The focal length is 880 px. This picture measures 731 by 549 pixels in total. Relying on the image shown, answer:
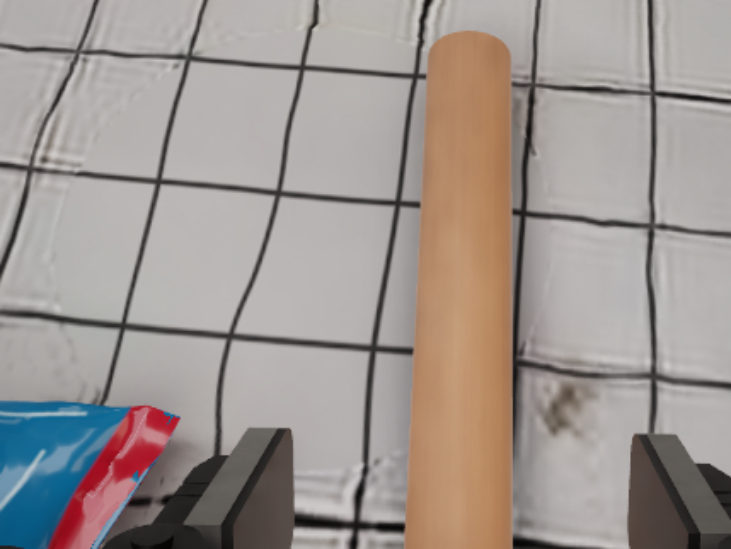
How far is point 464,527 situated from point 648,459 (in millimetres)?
79

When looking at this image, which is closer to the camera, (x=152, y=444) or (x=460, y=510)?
(x=460, y=510)

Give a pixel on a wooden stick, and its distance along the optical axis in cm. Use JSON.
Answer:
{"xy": [472, 403], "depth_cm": 21.6}

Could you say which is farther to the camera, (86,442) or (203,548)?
(86,442)

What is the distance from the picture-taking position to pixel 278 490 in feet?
0.476

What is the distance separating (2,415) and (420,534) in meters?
0.104

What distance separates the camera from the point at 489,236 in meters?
0.235

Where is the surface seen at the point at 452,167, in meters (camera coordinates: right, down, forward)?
(0.024, -0.030, 0.243)

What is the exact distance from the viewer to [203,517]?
0.396ft

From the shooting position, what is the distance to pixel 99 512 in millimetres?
220

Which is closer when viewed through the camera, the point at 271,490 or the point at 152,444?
the point at 271,490

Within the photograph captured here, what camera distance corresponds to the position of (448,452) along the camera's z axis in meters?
0.212

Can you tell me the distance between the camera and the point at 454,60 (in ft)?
0.846

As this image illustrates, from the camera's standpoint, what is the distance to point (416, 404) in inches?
8.81

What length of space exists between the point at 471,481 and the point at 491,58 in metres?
0.124

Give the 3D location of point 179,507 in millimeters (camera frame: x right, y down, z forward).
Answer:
(-27, 34, 133)

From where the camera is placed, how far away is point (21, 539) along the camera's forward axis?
214mm
